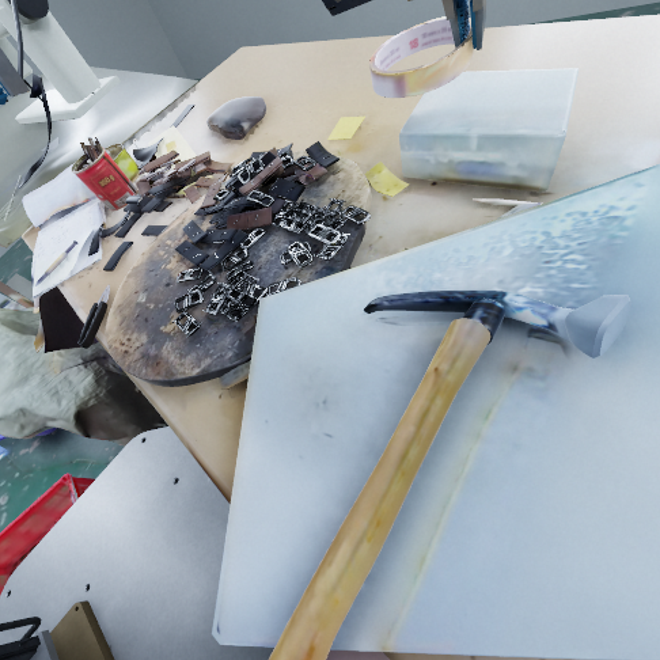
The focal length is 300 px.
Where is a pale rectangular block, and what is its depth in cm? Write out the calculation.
Position in the image: (471, 133)
Endpoints: (410, 114), (566, 131)
Span in the image = √((566 - 410)² + (131 - 114)²) = 157 px
Actual span ≈ 14.8 cm
Distance = focal length × actual span / span in the image = 300 × 14.8 / 157 = 28.3 cm
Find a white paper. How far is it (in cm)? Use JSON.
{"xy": [59, 223], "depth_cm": 56.8}
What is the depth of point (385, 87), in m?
0.268
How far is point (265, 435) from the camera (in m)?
0.231
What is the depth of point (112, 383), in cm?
89.4
